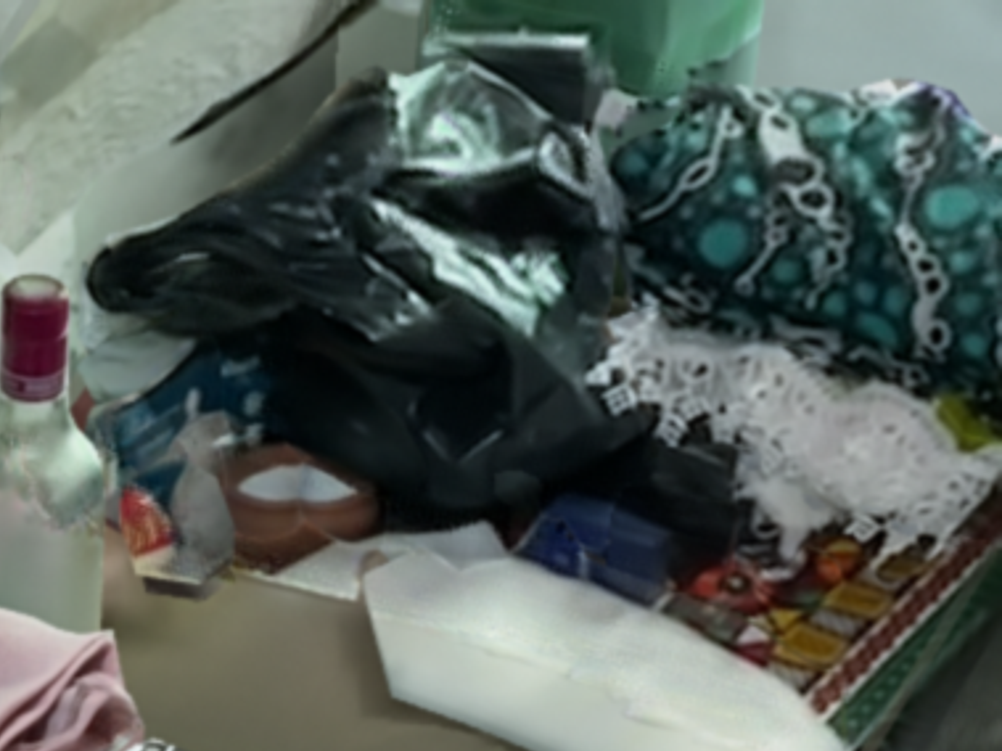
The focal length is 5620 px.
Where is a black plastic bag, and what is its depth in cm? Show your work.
Location: (376, 297)
Edges: (290, 143), (473, 566)
Size in pixels = √((473 − 290)² + (566 − 143)²) = 461 px
Real size ≈ 26.4 cm
Depth = focal length × real size / size in pixels = 5620 × 26.4 / 461 = 321.8 cm
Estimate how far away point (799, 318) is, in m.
3.248
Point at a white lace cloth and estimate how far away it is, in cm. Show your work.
Location: (852, 477)
Edges: (752, 554), (823, 359)
Size in pixels = √((823 − 752)² + (554 − 359)²) = 208 px
Real size ≈ 12.0 cm
Depth = focal length × real size / size in pixels = 5620 × 12.0 / 208 = 324.2 cm
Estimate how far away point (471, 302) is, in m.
3.168
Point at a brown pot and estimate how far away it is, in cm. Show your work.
Location: (350, 527)
Edges: (296, 491), (385, 530)
Size in pixels = √((385 − 296)² + (530 − 491)²) = 97 px
Real size ≈ 5.9 cm
Depth = focal length × real size / size in pixels = 5620 × 5.9 / 97 = 341.8 cm
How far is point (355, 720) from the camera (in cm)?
317.0
